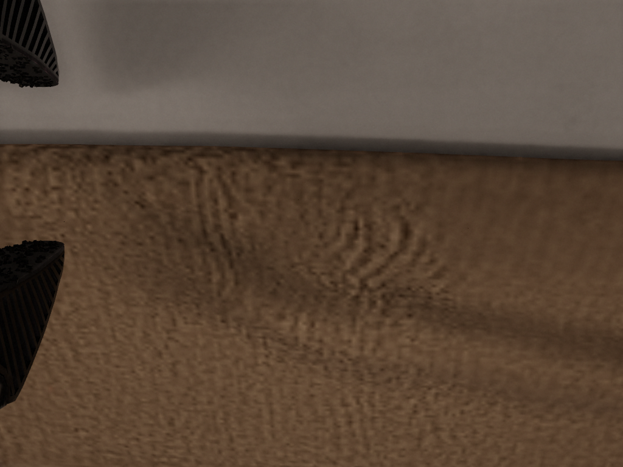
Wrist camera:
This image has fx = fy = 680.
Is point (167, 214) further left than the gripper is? No.
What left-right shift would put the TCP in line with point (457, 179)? Looks like 4.8 inches to the right.
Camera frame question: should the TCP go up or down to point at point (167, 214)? Head down to aim at point (167, 214).
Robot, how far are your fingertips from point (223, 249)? I estimate 2.5 inches.
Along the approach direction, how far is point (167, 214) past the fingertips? 1.3 inches along the approach axis.
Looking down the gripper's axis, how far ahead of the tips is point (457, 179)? Point (457, 179): 1.0 inches.
